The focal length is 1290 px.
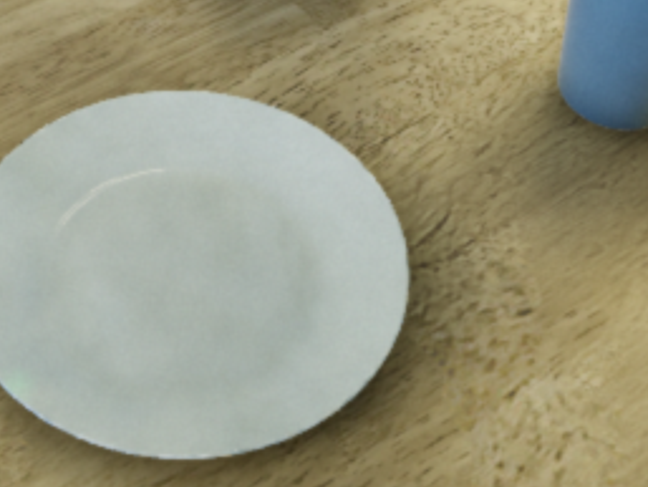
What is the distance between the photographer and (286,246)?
1.683ft

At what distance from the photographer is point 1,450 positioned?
45.2 cm

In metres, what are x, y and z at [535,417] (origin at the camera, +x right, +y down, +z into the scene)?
(0.079, 0.065, 0.484)

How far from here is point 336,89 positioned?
57.6 cm

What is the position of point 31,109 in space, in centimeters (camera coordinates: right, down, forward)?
(-12.6, -5.8, 54.9)

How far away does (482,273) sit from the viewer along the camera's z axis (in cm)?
52.2

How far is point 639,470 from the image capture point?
47.6 centimetres

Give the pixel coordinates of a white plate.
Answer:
(192,266)

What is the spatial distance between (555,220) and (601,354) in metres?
0.066

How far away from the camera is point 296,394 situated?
46.5 centimetres

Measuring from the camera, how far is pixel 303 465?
1.515 ft

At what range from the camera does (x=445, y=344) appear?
19.67 inches
